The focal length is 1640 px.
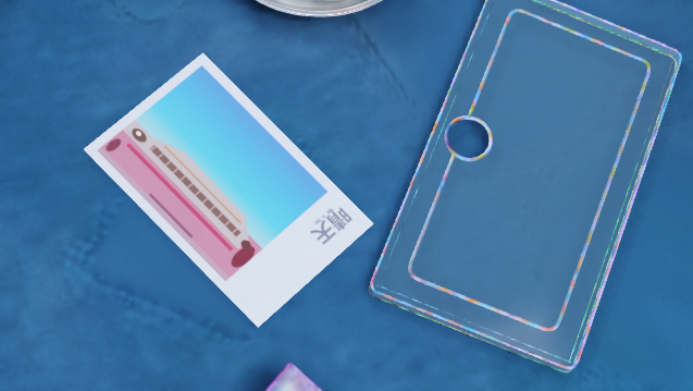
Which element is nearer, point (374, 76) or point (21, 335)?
point (21, 335)

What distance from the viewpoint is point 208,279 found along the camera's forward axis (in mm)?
881

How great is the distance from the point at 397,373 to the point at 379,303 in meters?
0.04

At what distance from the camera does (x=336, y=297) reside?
88.6 cm

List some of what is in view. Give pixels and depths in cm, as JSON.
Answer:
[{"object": "postcard", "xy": [222, 167], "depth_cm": 90.2}, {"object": "clear plastic lid", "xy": [573, 88], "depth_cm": 93.3}]

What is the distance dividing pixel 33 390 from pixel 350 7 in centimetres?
27.5

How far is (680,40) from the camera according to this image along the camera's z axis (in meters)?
0.96

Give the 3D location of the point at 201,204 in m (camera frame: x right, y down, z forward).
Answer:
(-0.079, 0.005, 0.893)

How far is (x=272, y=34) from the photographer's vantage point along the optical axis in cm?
93.4

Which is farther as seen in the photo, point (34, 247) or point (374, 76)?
point (374, 76)

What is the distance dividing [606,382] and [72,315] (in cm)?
28.9

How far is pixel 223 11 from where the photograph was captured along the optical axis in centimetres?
93.5

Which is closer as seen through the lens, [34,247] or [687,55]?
[34,247]

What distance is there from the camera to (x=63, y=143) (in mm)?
898

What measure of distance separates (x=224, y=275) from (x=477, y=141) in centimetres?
16.4

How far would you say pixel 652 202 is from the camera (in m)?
0.93

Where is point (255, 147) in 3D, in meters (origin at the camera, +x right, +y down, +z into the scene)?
(-0.051, -0.027, 0.908)

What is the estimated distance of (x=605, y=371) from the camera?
2.919ft
